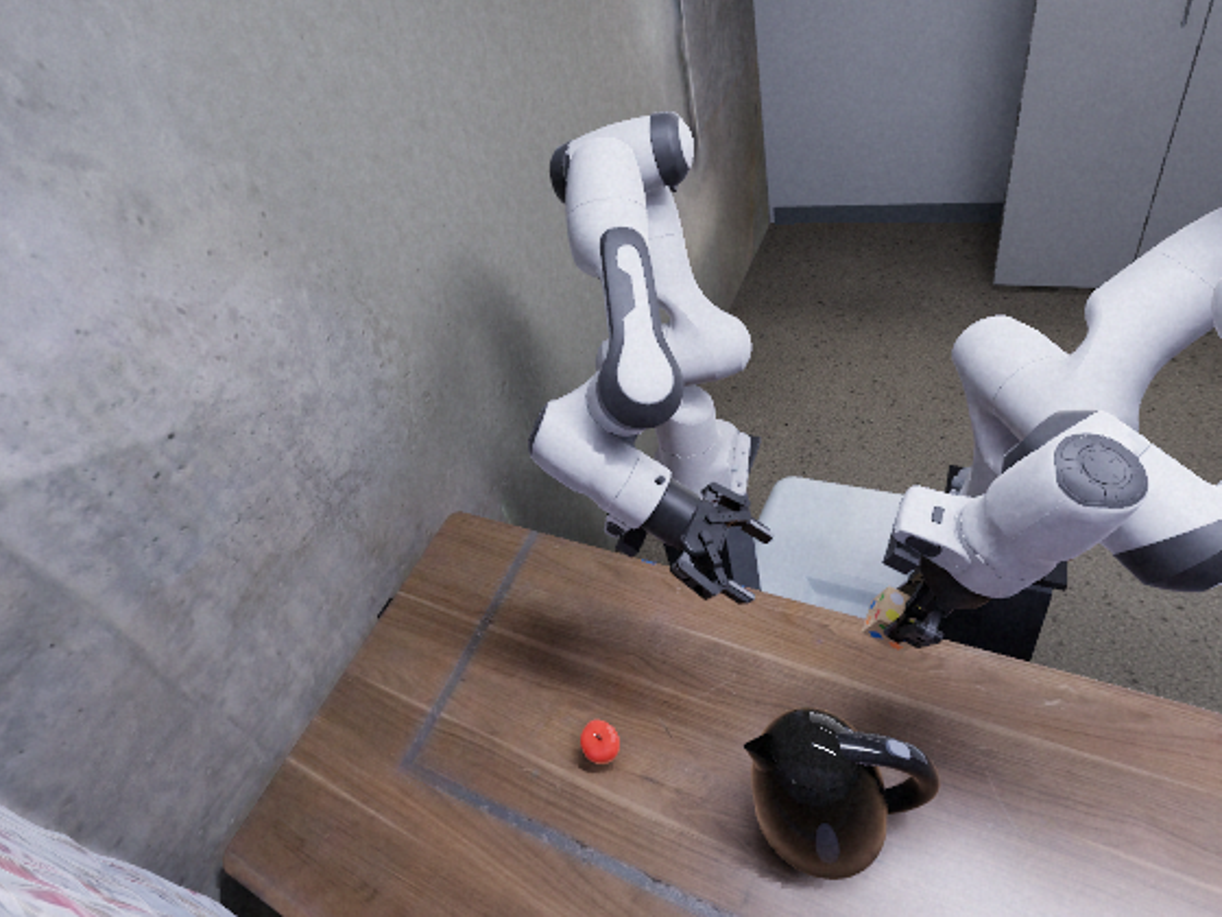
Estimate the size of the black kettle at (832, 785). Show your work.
Actual span ≈ 19.5 cm
Endpoints: (767, 725), (885, 835)
Span in the image = sqrt((885 - 767)^2 + (835 - 725)^2) = 161 px
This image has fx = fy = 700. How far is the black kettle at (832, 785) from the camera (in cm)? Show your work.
Depth = focal length * actual span / span in the image = 700 * 19.5 / 161 = 84.8 cm
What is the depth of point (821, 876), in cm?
88.2
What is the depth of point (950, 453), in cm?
228.2
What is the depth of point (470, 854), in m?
1.028
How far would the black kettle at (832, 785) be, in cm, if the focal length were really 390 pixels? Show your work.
Depth = focal length * actual span / span in the image = 390 * 19.5 / 161 = 47.2 cm
